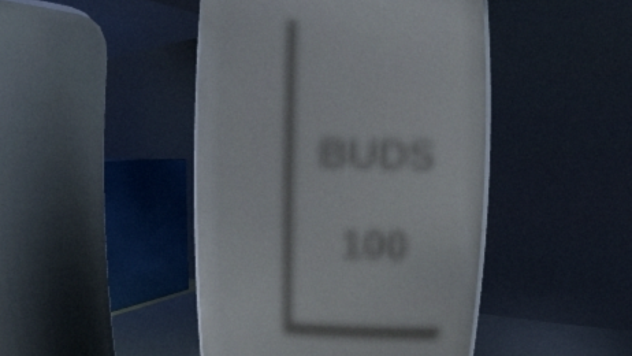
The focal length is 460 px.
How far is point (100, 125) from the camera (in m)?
0.158
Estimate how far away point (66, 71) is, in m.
0.139
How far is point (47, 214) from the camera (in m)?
0.137
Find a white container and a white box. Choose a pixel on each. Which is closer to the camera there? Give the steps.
White container: at (29, 177), depth: about 13.1 cm
White box: at (309, 102), depth: about 10.1 cm
Compare the depths: 10.1 < 13.1
Closer to the camera: white box
